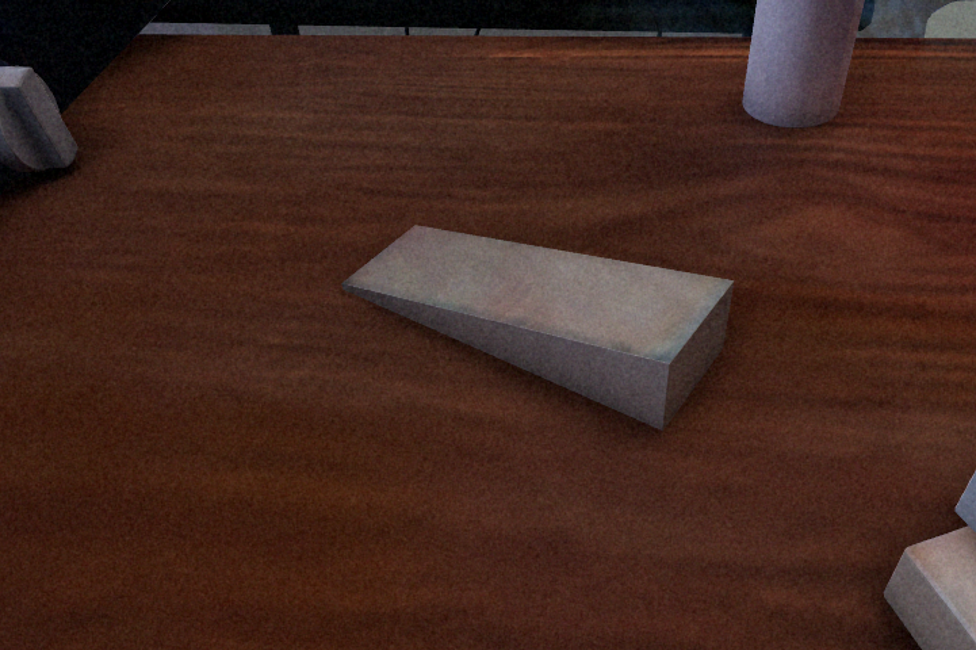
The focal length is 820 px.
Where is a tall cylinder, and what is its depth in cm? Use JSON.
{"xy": [814, 50], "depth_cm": 23.4}
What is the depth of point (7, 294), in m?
0.213
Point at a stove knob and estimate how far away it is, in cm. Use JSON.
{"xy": [41, 134], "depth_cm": 24.1}
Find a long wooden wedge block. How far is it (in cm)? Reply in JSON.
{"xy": [585, 345], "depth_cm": 16.7}
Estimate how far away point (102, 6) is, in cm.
30.1
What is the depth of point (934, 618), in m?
0.128
